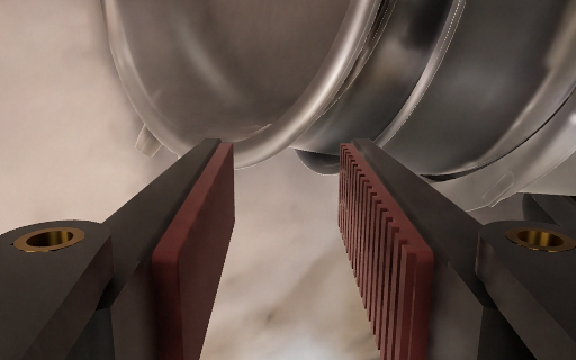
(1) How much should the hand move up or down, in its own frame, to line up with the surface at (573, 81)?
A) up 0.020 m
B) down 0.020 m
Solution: A
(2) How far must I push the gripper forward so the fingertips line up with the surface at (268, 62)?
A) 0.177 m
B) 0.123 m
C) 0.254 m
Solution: A
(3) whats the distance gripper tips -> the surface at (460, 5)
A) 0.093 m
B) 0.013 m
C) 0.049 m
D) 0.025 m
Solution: A
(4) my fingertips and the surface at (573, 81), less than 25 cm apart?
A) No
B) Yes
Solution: B
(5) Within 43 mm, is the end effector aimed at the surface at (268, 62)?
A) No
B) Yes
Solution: B
